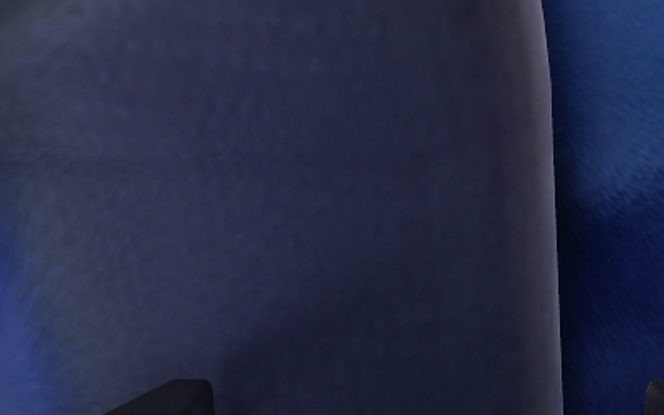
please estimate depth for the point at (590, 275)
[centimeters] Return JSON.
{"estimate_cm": 12.7}
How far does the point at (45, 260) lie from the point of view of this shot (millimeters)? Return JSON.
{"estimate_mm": 113}
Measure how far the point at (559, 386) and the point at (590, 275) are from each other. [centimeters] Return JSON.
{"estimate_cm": 1.6}
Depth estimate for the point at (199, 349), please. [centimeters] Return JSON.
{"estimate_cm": 10.8}
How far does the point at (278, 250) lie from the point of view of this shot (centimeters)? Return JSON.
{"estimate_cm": 10.1}
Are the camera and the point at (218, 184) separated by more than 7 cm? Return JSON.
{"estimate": true}
